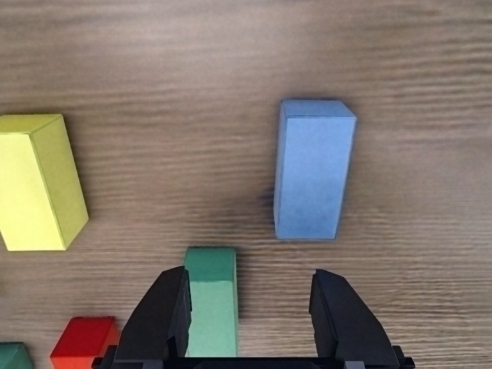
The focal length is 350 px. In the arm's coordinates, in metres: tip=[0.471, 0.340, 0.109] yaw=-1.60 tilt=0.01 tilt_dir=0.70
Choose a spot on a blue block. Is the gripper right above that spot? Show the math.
Blue block: at (302, 166)
Going straight down, the gripper lands at: (250, 218)
Offset right in the picture: about 0.022 m
Offset up in the picture: about 0.045 m
Picture right, in the arm's axes = (cos(yaw), sin(yaw)) = (cos(-1.60), sin(-1.60)) = (-0.029, -1.000)
Picture up, in the arm's axes = (-sin(yaw), cos(yaw)) = (1.000, -0.029)
Move = offset right * picture right + offset up * picture up = 0.022 * (-0.029, -1.000) + 0.045 * (1.000, -0.029) = (0.044, -0.023) m
Goal = tip + move = (0.471, 0.340) + (0.044, -0.023) = (0.515, 0.317) m
Distance to move = sqrt(0.044^2 + (-0.023)^2) = 0.050 m
Lined up (within 0.02 m)? 0.050 >= 0.02, so no
